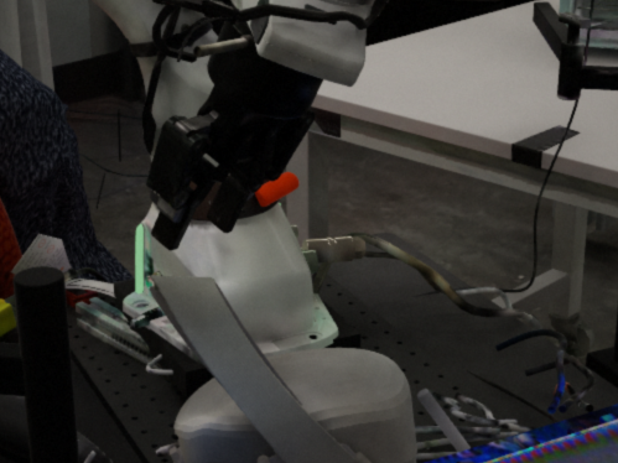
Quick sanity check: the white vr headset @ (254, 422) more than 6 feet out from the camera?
No
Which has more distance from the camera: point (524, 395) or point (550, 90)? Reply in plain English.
It would be point (550, 90).
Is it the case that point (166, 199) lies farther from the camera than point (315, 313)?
No
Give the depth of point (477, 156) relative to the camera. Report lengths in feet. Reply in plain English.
Roughly 6.0 feet.
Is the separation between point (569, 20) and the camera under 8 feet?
Yes
